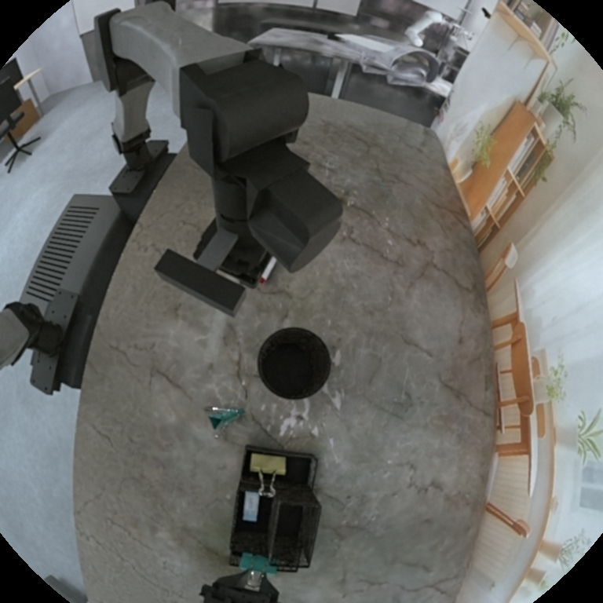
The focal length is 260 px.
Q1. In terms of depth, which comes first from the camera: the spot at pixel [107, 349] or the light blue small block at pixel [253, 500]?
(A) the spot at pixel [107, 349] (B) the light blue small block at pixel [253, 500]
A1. (B) the light blue small block at pixel [253, 500]

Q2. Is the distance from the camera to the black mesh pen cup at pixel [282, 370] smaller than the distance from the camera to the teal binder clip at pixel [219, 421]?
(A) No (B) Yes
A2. (A) No

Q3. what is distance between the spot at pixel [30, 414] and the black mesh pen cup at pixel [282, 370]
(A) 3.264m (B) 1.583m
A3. (B) 1.583m

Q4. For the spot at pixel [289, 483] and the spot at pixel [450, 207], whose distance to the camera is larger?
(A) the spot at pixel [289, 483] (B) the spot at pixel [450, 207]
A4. (B) the spot at pixel [450, 207]

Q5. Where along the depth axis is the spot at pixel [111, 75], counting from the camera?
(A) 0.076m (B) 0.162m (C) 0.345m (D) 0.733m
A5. (B) 0.162m

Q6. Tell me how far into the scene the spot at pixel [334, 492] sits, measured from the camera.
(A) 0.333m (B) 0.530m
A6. (A) 0.333m

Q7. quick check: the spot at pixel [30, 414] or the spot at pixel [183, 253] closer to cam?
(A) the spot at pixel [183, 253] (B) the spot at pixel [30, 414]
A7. (A) the spot at pixel [183, 253]

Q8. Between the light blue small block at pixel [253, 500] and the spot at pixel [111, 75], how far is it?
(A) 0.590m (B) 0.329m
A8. (A) 0.590m

